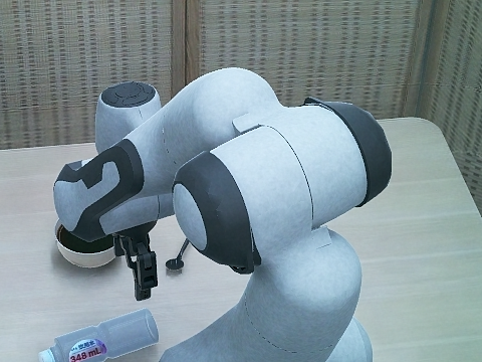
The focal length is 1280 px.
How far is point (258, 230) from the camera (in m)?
1.18
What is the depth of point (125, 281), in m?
2.07
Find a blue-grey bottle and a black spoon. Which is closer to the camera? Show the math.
Blue-grey bottle: at (99, 341), depth ≈ 190.5 cm
Black spoon: at (174, 262), depth ≈ 210.1 cm
Depths: 190.5 < 210.1
Answer: blue-grey bottle
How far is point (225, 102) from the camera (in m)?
1.25
